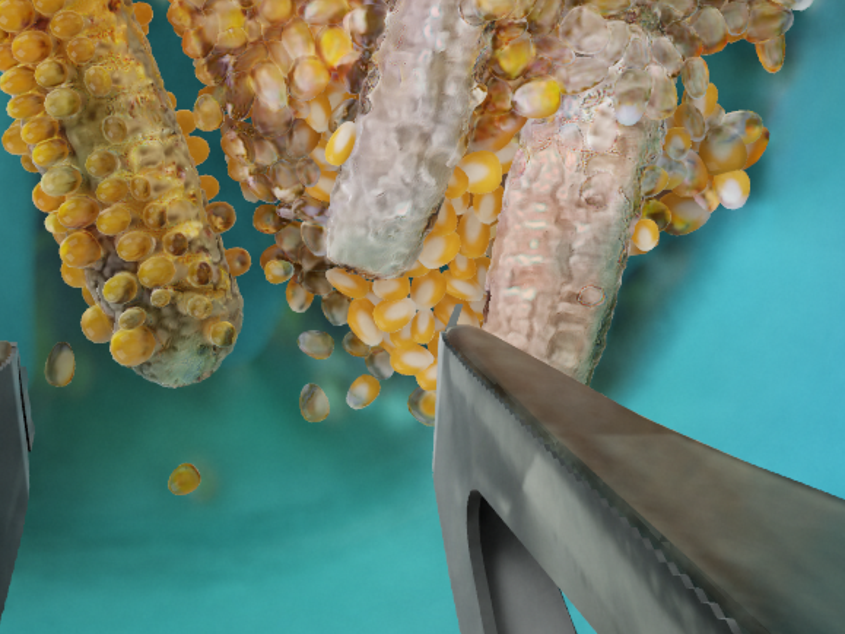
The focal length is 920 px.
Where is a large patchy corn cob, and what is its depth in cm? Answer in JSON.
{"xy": [97, 69], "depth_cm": 20.1}
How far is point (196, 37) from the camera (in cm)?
21.7
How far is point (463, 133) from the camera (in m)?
0.22
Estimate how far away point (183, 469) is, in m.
0.25
